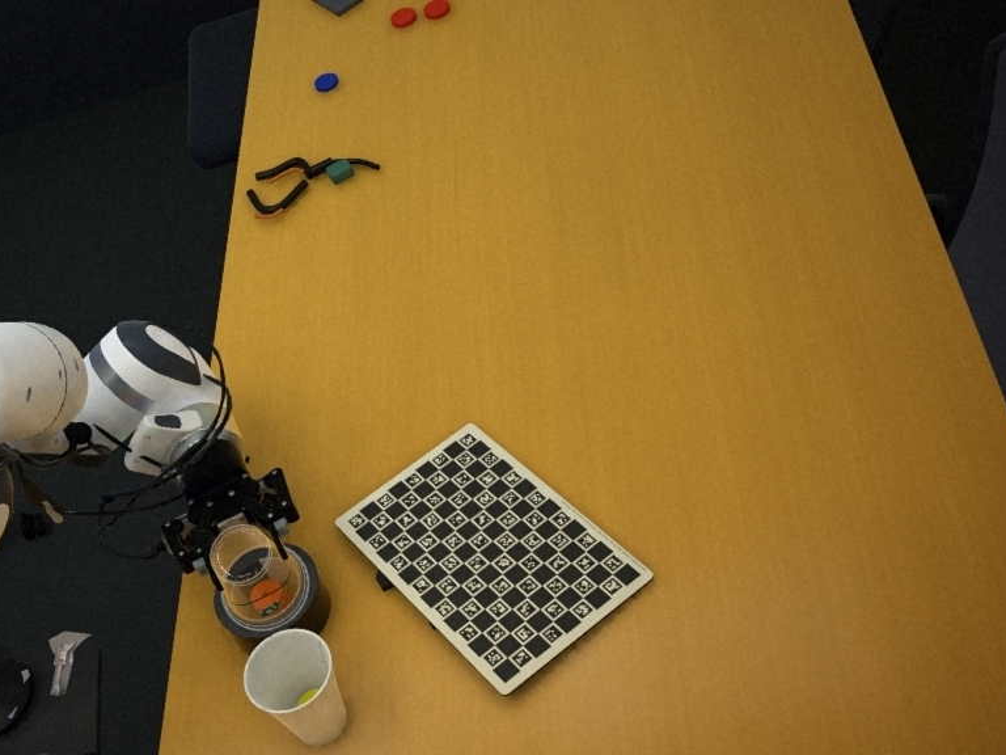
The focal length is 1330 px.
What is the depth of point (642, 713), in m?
1.256
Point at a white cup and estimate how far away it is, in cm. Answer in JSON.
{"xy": [288, 650], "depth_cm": 132.0}
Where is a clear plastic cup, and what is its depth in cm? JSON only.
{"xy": [256, 590], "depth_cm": 131.9}
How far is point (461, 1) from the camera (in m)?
2.109
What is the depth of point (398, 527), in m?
1.461
